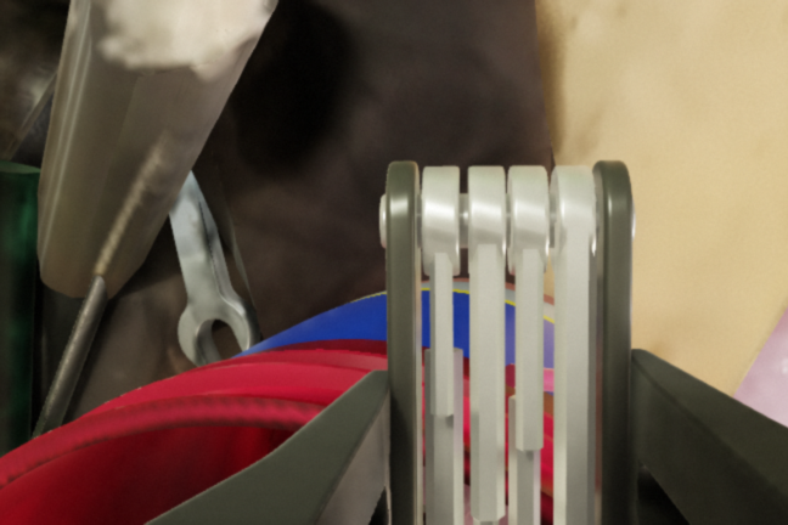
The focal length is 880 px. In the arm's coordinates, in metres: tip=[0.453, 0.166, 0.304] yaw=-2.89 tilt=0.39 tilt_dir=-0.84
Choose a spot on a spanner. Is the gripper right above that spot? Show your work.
Spanner: pixel (226, 304)
Where the gripper would land: (594, 230)
Offset right in the picture ≈ -0.145 m
Offset up in the picture ≈ -0.031 m
Picture right, in the arm's axes = (cos(yaw), sin(yaw)) = (cos(-2.89), sin(-2.89)) = (-0.969, -0.249)
Picture up, in the arm's axes = (-sin(yaw), cos(yaw)) = (0.249, -0.969)
Move = offset right · picture right + offset up · picture up = -0.145 · (-0.969, -0.249) + (-0.031) · (0.249, -0.969) = (0.133, 0.066) m
Goal = tip + move = (0.453, 0.166) + (0.133, 0.066) = (0.586, 0.232) m
Distance to move = √(0.133² + 0.066²) = 0.148 m
Lined up (within 0.02 m)? 0.148 ≥ 0.02, so no
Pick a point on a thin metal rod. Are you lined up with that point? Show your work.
Thin metal rod: pixel (76, 354)
Where the gripper would land: (594, 230)
Offset right in the picture ≈ -0.212 m
Offset up in the picture ≈ -0.053 m
Picture right, in the arm's axes = (cos(yaw), sin(yaw)) = (cos(-2.89), sin(-2.89)) = (-0.969, -0.249)
Picture up, in the arm's axes = (-sin(yaw), cos(yaw)) = (0.249, -0.969)
Move = offset right · picture right + offset up · picture up = -0.212 · (-0.969, -0.249) + (-0.053) · (0.249, -0.969) = (0.192, 0.104) m
Goal = tip + move = (0.453, 0.166) + (0.192, 0.104) = (0.645, 0.270) m
Distance to move = √(0.192² + 0.104²) = 0.218 m
Lined up (within 0.02 m)? 0.218 ≥ 0.02, so no
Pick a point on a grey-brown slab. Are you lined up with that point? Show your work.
Grey-brown slab: pixel (153, 113)
Where the gripper would land: (594, 230)
Offset right in the picture ≈ -0.122 m
Offset up in the picture ≈ 0.042 m
Picture right, in the arm's axes = (cos(yaw), sin(yaw)) = (cos(-2.89), sin(-2.89)) = (-0.969, -0.249)
Picture up, in the arm's axes = (-sin(yaw), cos(yaw)) = (0.249, -0.969)
Move = offset right · picture right + offset up · picture up = -0.122 · (-0.969, -0.249) + 0.042 · (0.249, -0.969) = (0.129, -0.010) m
Goal = tip + move = (0.453, 0.166) + (0.129, -0.010) = (0.582, 0.156) m
Distance to move = √(0.129² + (-0.010)²) = 0.129 m
Lined up (within 0.02 m)? 0.129 ≥ 0.02, so no
